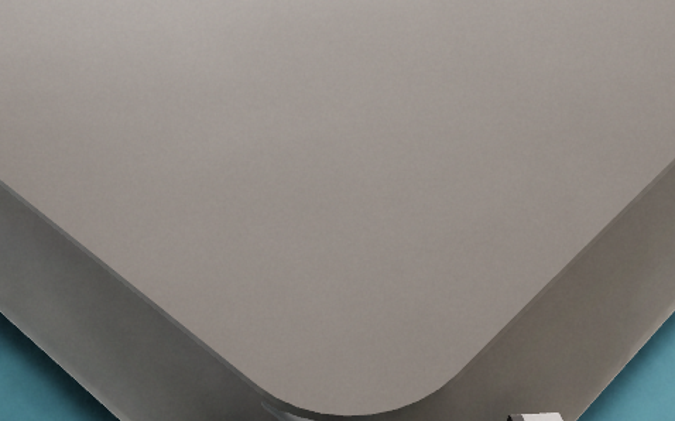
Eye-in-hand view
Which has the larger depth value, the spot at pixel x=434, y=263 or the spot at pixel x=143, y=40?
The spot at pixel x=143, y=40
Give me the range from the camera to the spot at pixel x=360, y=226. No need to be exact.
Approximately 0.16 m
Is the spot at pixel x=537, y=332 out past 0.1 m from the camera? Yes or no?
Yes
